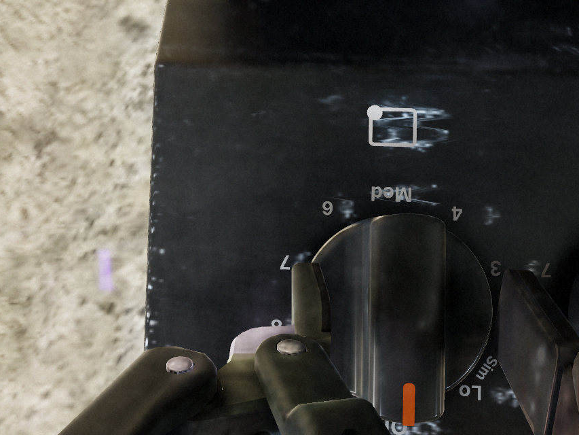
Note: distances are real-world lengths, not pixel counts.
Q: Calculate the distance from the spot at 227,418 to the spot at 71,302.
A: ~20.5 cm
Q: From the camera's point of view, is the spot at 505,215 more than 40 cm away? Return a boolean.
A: false
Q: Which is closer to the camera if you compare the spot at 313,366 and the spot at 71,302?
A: the spot at 313,366
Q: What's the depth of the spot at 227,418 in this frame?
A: ~11.7 cm
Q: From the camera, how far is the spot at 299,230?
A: ~20.5 cm
